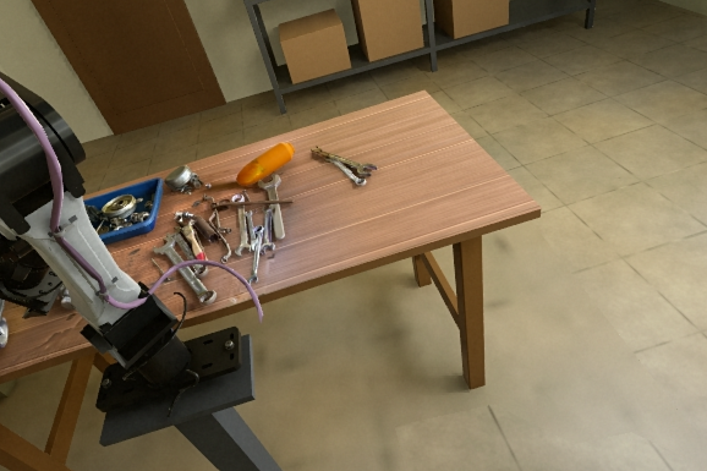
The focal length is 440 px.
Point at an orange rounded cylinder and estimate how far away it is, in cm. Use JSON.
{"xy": [264, 160], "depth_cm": 97.5}
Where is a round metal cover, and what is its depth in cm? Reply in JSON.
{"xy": [121, 209], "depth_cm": 98.9}
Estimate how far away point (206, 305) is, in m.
0.73
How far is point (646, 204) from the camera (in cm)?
154.2
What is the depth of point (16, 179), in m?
0.33
